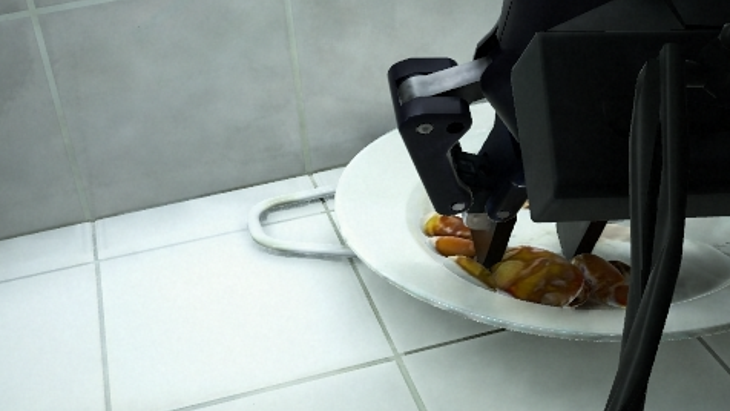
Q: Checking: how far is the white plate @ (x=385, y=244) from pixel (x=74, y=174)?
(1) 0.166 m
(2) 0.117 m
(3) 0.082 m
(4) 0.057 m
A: (1)
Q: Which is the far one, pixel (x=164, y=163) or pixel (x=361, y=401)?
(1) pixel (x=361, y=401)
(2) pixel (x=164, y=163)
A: (2)
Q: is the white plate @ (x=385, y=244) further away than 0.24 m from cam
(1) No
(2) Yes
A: (2)
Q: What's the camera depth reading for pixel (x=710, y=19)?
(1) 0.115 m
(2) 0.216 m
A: (2)
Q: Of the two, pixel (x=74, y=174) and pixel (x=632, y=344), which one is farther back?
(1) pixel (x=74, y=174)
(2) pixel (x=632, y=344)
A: (1)
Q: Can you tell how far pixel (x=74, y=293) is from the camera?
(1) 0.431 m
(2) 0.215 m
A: (1)
